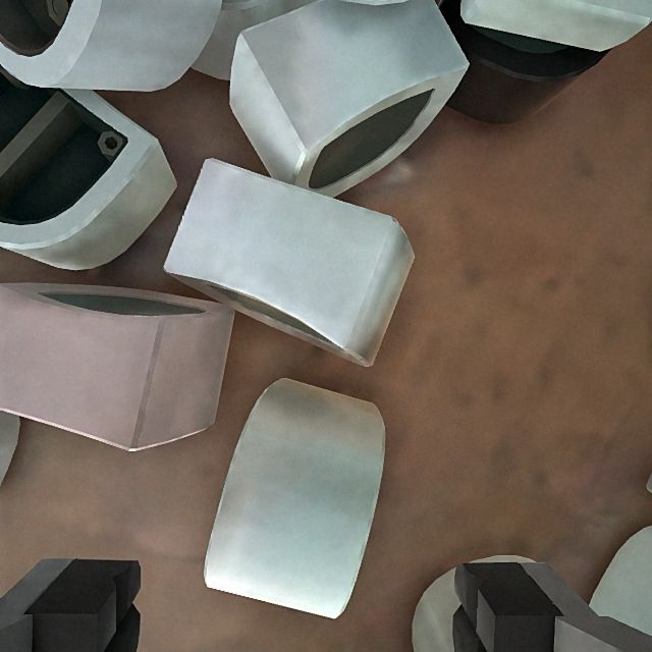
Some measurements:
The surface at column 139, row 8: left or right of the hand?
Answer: left
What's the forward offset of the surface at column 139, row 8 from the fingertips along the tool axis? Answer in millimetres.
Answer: 6
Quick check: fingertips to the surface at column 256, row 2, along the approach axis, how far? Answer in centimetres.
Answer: 2.6
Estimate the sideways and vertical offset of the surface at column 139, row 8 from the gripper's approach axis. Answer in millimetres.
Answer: left by 28; up by 102
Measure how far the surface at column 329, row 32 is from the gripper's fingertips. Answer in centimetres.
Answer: 10.5
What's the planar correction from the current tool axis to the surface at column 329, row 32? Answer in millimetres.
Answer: right by 6; up by 104
